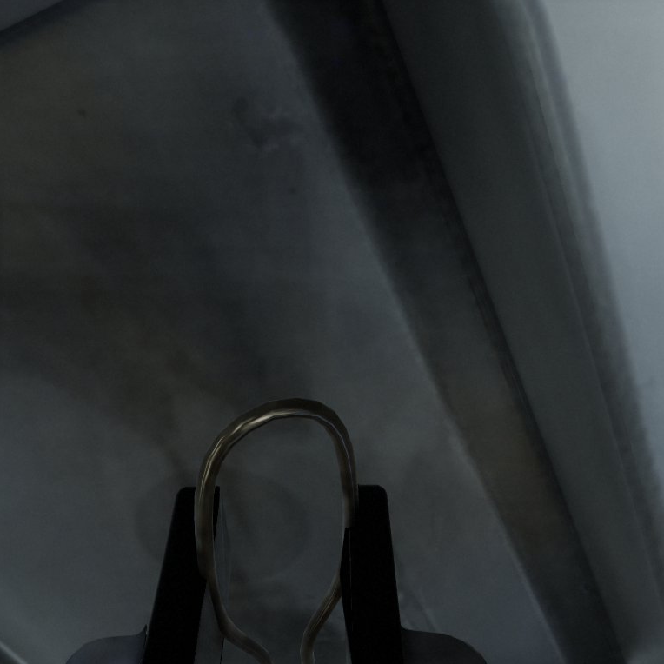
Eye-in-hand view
What's the z-distance of the surface at (x=572, y=578) from the camera?
(A) 33.5 centimeters
(B) 9.9 centimeters
(C) 18.2 centimeters
Answer:
C
Of the surface at (x=403, y=577) and the hanging utensil at pixel (x=204, y=529), which is a longer way from the camera?
(A) the hanging utensil at pixel (x=204, y=529)
(B) the surface at (x=403, y=577)
Answer:
B
Can you tell me which is farther away, the surface at (x=221, y=190) or the surface at (x=328, y=521)?
(A) the surface at (x=328, y=521)
(B) the surface at (x=221, y=190)
Answer:
A
Tell me if the surface at (x=454, y=51) is farther away than the surface at (x=164, y=484).
(A) Yes
(B) No
Answer:
B
How far does the camera sit from the surface at (x=660, y=527)?
(A) 6.7 centimeters
(B) 14.0 centimeters
(C) 3.2 centimeters
(D) 1.5 centimeters
Answer:
A
